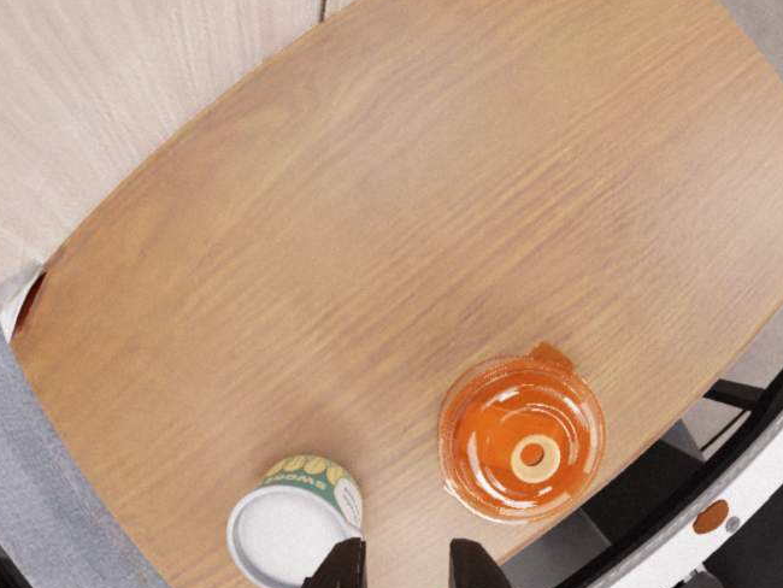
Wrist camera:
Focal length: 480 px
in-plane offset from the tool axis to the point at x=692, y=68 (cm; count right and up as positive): (20, 27)
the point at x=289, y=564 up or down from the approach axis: down
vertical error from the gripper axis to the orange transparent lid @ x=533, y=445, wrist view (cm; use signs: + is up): 4
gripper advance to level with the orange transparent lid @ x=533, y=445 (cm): 4
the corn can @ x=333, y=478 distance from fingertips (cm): 8
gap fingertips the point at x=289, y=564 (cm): 8
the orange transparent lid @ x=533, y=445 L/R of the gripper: right
